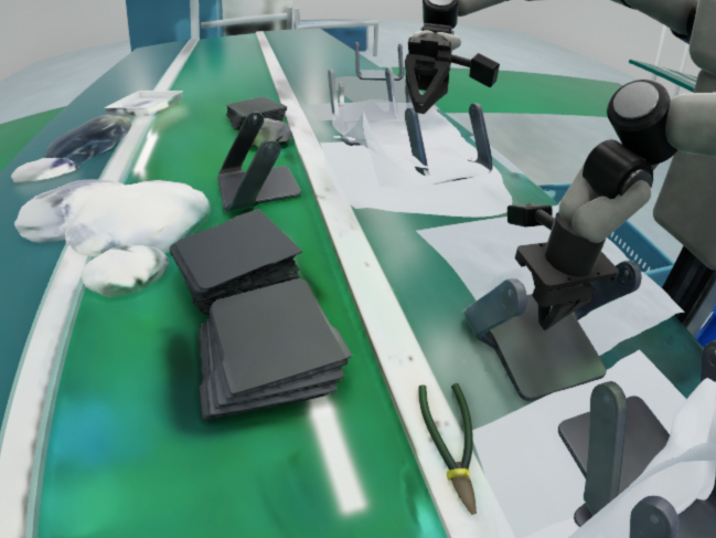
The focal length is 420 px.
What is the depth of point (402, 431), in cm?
41.0
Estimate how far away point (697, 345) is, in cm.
48.6
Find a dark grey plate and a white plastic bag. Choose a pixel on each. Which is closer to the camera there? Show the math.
Dark grey plate: at (247, 324), depth ≈ 47.5 cm
White plastic bag: at (129, 253), depth ≈ 55.5 cm
Depths: 47.5 < 55.5
Closer to the camera: dark grey plate
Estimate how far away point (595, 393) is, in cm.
29.9
